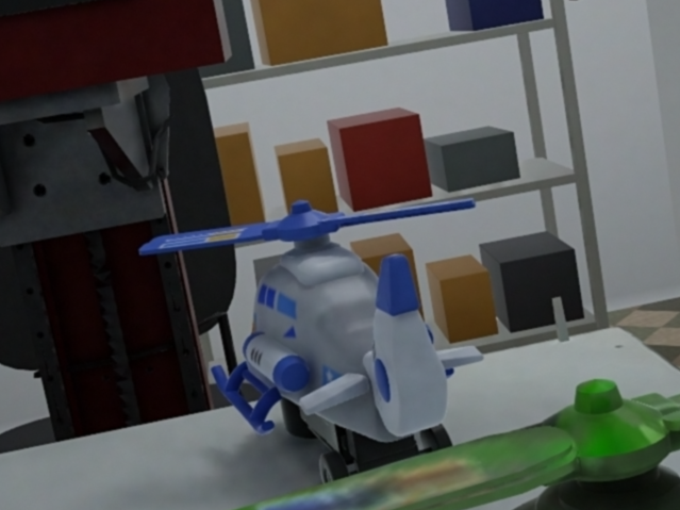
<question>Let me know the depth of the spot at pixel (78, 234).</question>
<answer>40.7 in</answer>
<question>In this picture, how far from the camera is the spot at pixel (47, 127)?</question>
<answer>37.3 in</answer>
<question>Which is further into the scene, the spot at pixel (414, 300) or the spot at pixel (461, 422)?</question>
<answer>the spot at pixel (461, 422)</answer>
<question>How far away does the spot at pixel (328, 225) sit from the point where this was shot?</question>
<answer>20.2 in</answer>
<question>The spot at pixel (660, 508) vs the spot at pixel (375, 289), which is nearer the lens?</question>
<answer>the spot at pixel (660, 508)</answer>
